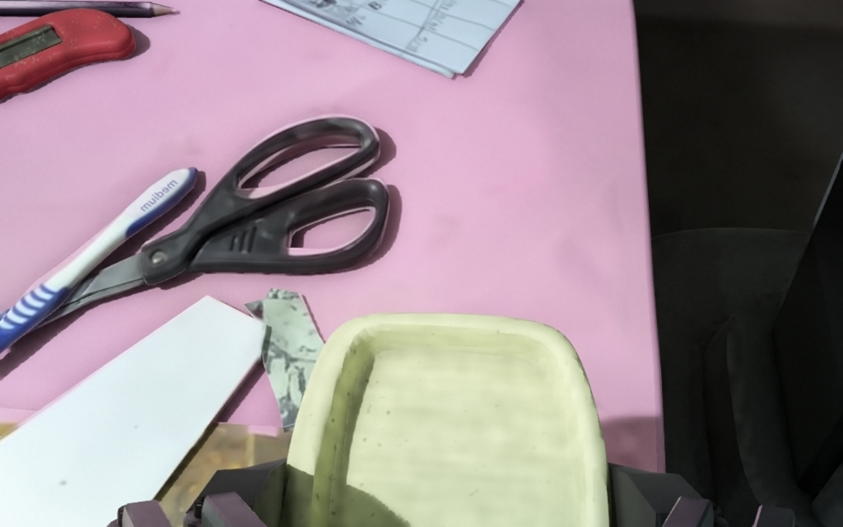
### With respect to the gripper, is the black scissors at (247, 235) located on the left or on the right? Reply in plain English.
To bring the tool in line with the black scissors, nudge it left.

### Which way is the red utility knife from the fingertips, left or right, and how far? Reply in plain English.
The lateral shift required before the jaws line up with the red utility knife is 19.3 cm to the left.

### Determine the vertical component, in the gripper camera image, of the red utility knife's offset from the gripper's pointing line. Reply in plain English.
Relative to where the jaws point in the wrist view, the red utility knife is 15.2 cm up.

